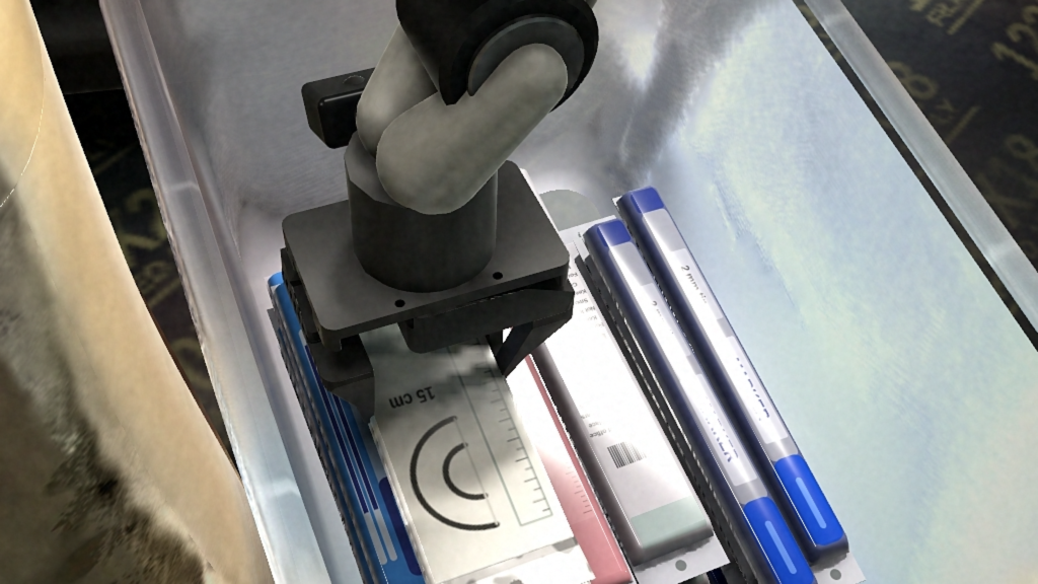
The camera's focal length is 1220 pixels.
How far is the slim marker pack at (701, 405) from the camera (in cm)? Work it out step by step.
Physical size ≈ 2.3 cm
Opposite edges: (675, 420), (717, 397)
Size in pixels = √((717 − 675)² + (420 − 397)²) = 48 px
Depth = focal length × physical size / size in pixels = 1220 × 2.3 / 48 = 58.5 cm
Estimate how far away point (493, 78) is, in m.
0.397
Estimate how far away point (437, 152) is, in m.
0.414
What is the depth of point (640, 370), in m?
0.621
